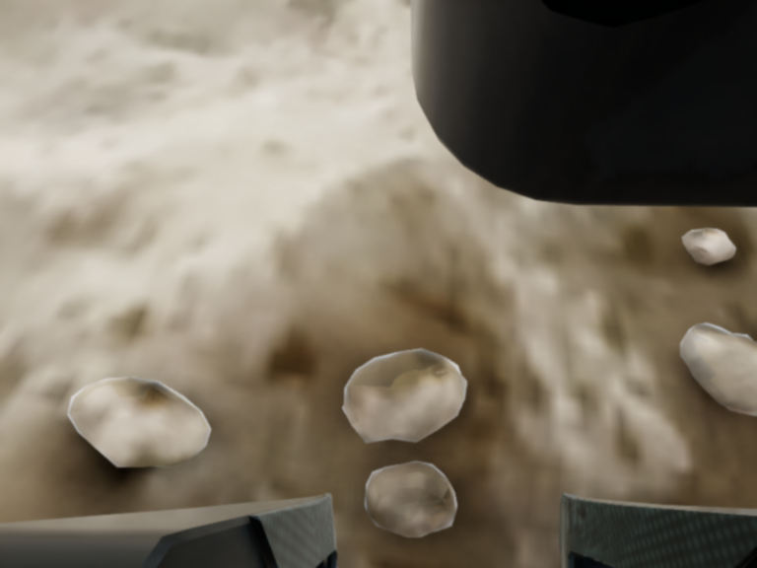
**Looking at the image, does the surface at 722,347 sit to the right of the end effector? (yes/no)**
yes

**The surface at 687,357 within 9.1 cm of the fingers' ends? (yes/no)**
yes

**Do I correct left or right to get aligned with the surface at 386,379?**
For the surface at 386,379, it's left.

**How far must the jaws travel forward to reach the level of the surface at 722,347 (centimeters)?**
1.8 cm forward.

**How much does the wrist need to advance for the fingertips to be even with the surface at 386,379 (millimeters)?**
Roughly 6 mm ahead of the tips.

